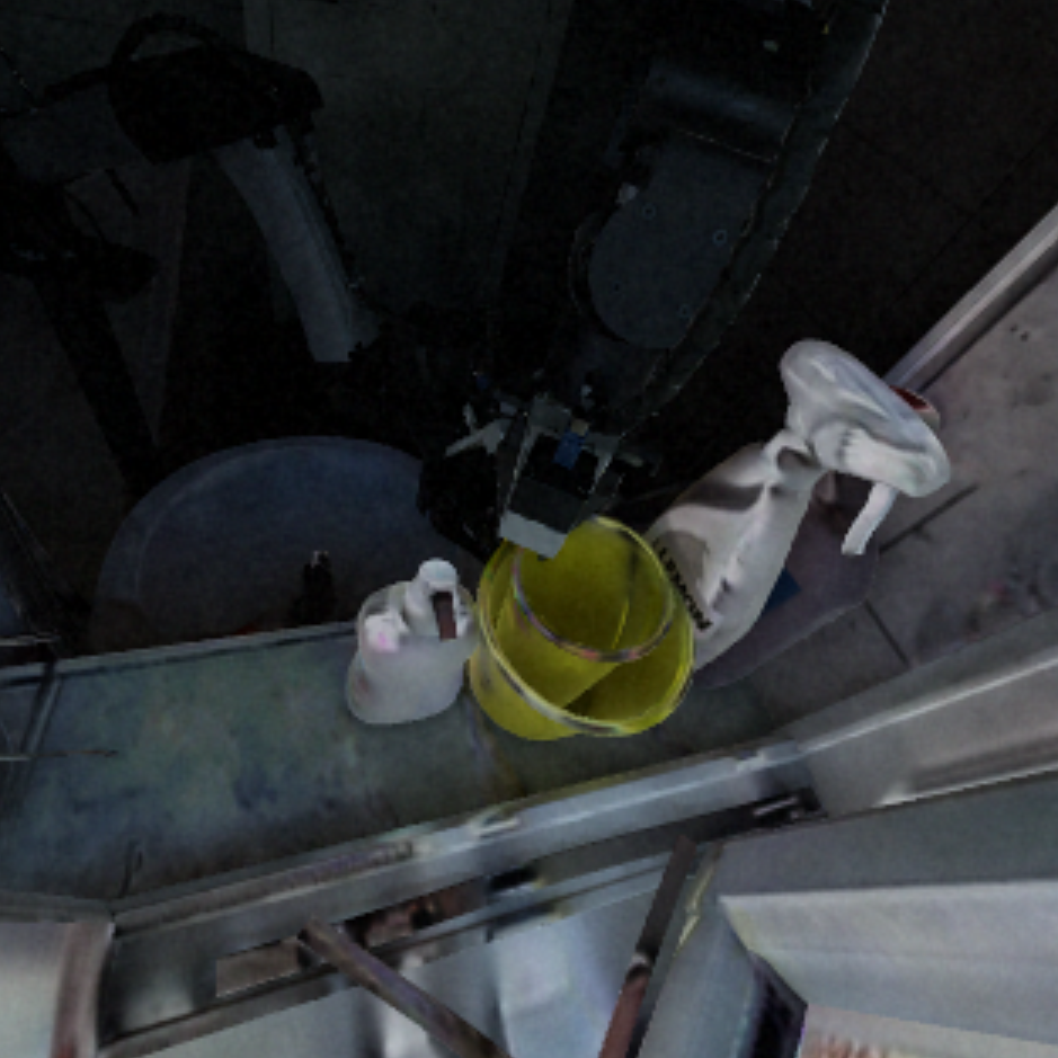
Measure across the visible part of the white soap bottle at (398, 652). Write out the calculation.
Actual span ≈ 6.7 cm
Edge pixels: (358, 650), (469, 657)
Apparent span = √((469 - 358)² + (657 - 650)²) = 111 px
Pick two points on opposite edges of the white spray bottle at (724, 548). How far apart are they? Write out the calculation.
Actual span ≈ 8.7 cm
Edge pixels: (676, 500), (770, 594)
Apparent span = √((770 - 676)² + (594 - 500)²) = 133 px
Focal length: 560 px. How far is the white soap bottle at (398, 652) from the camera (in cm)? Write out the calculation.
Distance = focal length · actual span / apparent span = 560 · 6.7 / 111 = 33.8 cm
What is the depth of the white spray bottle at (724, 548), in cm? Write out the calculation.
Distance = focal length · actual span / apparent span = 560 · 8.7 / 133 = 36.6 cm
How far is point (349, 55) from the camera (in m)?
1.59
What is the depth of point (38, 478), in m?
1.41
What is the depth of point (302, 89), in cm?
42.0
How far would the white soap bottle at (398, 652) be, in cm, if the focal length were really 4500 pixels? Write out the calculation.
Distance = focal length · actual span / apparent span = 4500 · 6.7 / 111 = 271.6 cm
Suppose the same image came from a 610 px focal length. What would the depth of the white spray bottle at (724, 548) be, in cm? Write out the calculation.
Distance = focal length · actual span / apparent span = 610 · 8.7 / 133 = 39.9 cm
